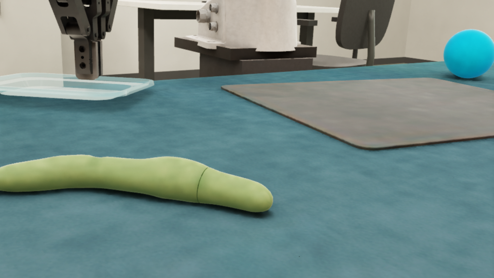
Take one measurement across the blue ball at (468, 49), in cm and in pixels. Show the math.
Real span ≈ 6.3 cm
Endpoints: (468, 29), (468, 78)
Span in pixels = 78 - 29 = 49 px
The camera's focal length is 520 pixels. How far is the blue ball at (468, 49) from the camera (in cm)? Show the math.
Distance from the camera = focal length * real span / span in pixels = 520 * 6.3 / 49 = 66.9 cm
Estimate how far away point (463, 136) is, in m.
0.381
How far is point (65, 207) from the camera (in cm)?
23.6
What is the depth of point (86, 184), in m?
0.254
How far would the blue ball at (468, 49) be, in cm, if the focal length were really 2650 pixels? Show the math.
Distance from the camera = focal length * real span / span in pixels = 2650 * 6.3 / 49 = 340.7 cm
